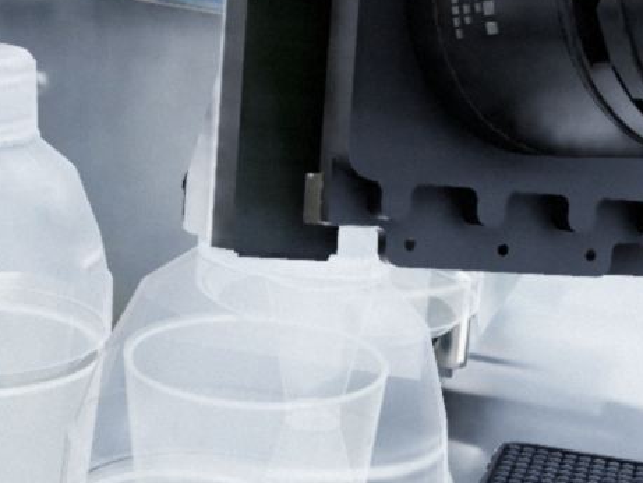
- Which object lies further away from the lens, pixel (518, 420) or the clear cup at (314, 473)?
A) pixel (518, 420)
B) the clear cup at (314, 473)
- A)
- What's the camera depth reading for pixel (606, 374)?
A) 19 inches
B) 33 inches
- B)
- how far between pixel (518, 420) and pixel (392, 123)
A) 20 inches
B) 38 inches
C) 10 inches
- A)
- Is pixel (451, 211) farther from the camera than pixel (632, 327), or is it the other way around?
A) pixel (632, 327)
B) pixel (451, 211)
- A)
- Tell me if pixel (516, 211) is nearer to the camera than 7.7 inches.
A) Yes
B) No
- B)
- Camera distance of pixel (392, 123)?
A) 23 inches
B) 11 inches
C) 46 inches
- B)
